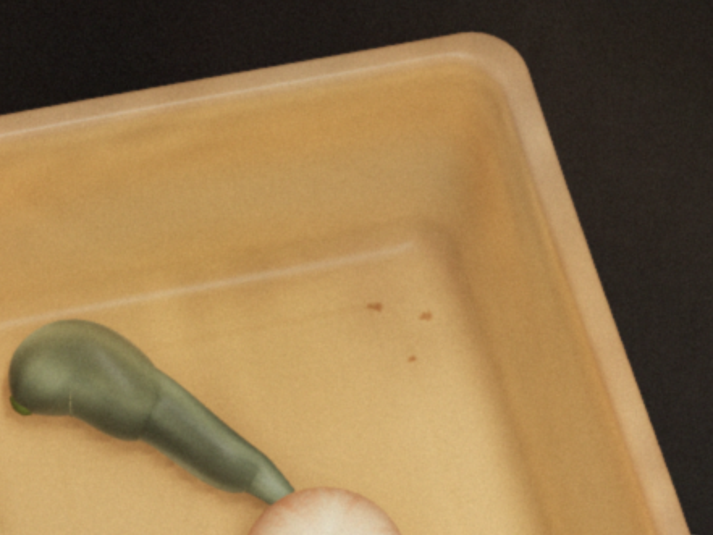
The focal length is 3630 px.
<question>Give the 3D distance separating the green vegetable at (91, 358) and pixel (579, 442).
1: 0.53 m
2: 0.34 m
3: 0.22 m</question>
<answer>3</answer>
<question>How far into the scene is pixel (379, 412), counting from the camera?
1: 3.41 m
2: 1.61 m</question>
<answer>2</answer>
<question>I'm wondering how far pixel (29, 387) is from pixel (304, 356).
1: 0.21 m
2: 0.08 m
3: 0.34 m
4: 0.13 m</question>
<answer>4</answer>
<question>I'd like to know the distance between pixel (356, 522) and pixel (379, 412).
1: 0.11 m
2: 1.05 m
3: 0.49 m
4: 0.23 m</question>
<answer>1</answer>
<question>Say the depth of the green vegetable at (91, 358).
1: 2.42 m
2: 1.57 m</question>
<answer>2</answer>
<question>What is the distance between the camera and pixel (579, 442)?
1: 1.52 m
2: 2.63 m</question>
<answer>1</answer>
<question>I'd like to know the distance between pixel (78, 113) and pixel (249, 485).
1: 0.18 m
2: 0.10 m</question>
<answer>1</answer>
